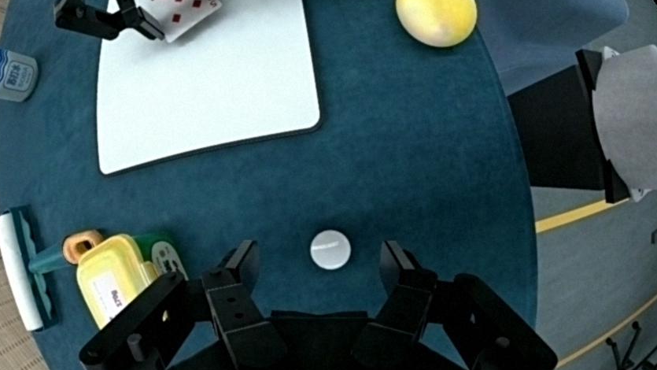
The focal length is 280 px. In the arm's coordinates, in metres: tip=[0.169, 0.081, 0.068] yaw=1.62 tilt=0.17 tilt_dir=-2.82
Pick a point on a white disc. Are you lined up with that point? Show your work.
White disc: pixel (332, 252)
Where the gripper would land: (323, 238)
Offset right in the picture: about 0.006 m
Offset up in the picture: about -0.010 m
Picture right, in the arm's axes = (cos(yaw), sin(yaw)) = (cos(1.62), sin(1.62)) = (-0.049, 0.999)
Picture up, in the arm's axes = (-sin(yaw), cos(yaw)) = (-0.999, -0.049)
Move = offset right * picture right + offset up * picture up = 0.006 * (-0.049, 0.999) + (-0.010) * (-0.999, -0.049) = (0.010, 0.006) m
Goal = tip + move = (0.169, 0.081) + (0.010, 0.006) = (0.179, 0.087) m
Distance to move = sqrt(0.010^2 + 0.006^2) = 0.012 m
Lined up (within 0.02 m)? 0.012 < 0.02, so yes
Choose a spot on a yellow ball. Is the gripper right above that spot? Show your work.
Yellow ball: pixel (430, 5)
Where the gripper would land: (323, 238)
Offset right in the picture: about 0.074 m
Offset up in the picture: about 0.164 m
Picture right, in the arm's axes = (cos(yaw), sin(yaw)) = (cos(1.62), sin(1.62)) = (-0.049, 0.999)
Picture up, in the arm's axes = (-sin(yaw), cos(yaw)) = (-0.999, -0.049)
Move = offset right * picture right + offset up * picture up = 0.074 * (-0.049, 0.999) + 0.164 * (-0.999, -0.049) = (-0.167, 0.066) m
Goal = tip + move = (0.169, 0.081) + (-0.167, 0.066) = (0.002, 0.147) m
Distance to move = sqrt((-0.167)^2 + 0.066^2) = 0.180 m
Lined up (within 0.02 m)? 0.180 >= 0.02, so no
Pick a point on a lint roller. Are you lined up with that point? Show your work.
Lint roller: pixel (22, 258)
Where the gripper would land: (323, 238)
Offset right in the picture: about -0.373 m
Offset up in the picture: about -0.035 m
Picture right, in the arm's axes = (cos(yaw), sin(yaw)) = (cos(1.62), sin(1.62)) = (-0.049, 0.999)
Picture up, in the arm's axes = (-sin(yaw), cos(yaw)) = (-0.999, -0.049)
Move = offset right * picture right + offset up * picture up = -0.373 * (-0.049, 0.999) + (-0.035) * (-0.999, -0.049) = (0.053, -0.371) m
Goal = tip + move = (0.169, 0.081) + (0.053, -0.371) = (0.222, -0.290) m
Distance to move = sqrt(0.053^2 + (-0.371)^2) = 0.375 m
Lined up (within 0.02 m)? 0.375 >= 0.02, so no
